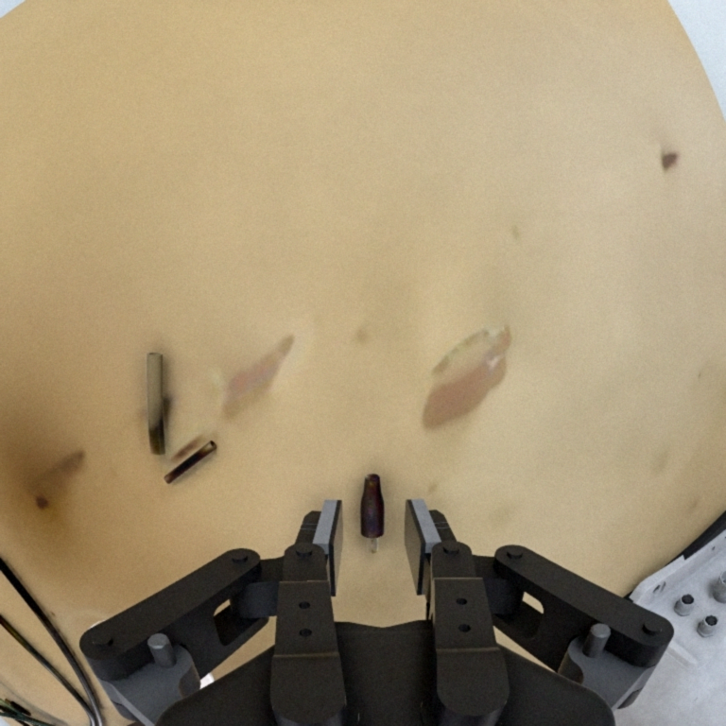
[request] What's the 3D distance the black cable at (78, 672) to the surface at (465, 141)? Use cm. Digits only.
[reply] 42.7
[request] Which is closer to the camera if you compare the surface at (331, 33) and the black cable at (78, 672)?
[reply] surface at (331, 33)
[request] Report the depth value at the sleeve at (158, 423). Use cm. Digits only.
[reply] 13.4
[request] Tell me the distance from the camera to the surface at (680, 237). Use cm. Digits only.
[reply] 15.4
[request] From where this photo was taken, how far away is the surface at (465, 141)? Use cm. Digits only.
[reply] 13.5
[request] I'm wondering how far the sleeve at (158, 423) is from the surface at (317, 498). Use cm. Digits only.
[reply] 7.4
[request] the depth at the surface at (479, 335)? Use cm. Digits only.
[reply] 14.9
